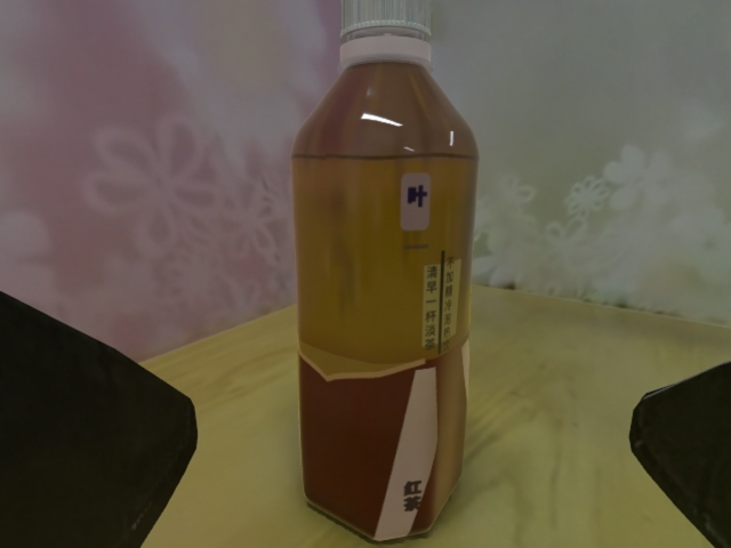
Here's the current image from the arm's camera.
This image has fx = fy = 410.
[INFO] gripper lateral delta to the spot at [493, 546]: 1.5 inches right
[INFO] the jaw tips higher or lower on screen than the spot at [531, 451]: higher
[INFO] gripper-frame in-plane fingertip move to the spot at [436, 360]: 0.6 inches right / 0.8 inches down
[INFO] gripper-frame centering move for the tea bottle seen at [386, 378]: 0.1 inches left / 0.9 inches down
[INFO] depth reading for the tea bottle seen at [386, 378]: 5.1 inches
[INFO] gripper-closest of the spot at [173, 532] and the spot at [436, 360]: the spot at [436, 360]
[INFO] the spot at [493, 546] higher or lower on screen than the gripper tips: lower
